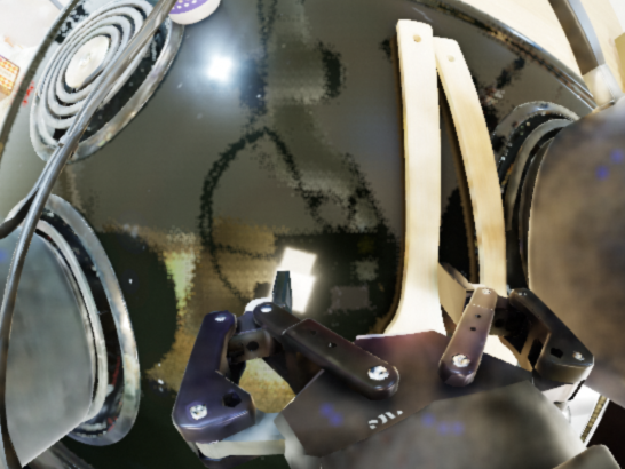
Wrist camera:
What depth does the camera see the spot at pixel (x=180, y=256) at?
The spot at pixel (x=180, y=256) sits about 16.2cm away.
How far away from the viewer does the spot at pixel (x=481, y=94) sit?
16.7cm or so.
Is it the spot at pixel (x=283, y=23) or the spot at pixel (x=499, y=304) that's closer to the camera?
It looks like the spot at pixel (x=499, y=304) is nearer.
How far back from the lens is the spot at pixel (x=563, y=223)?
Roughly 10.7cm from the viewpoint.
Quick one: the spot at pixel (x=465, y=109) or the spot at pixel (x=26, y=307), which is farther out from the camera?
The spot at pixel (x=465, y=109) is the more distant one.
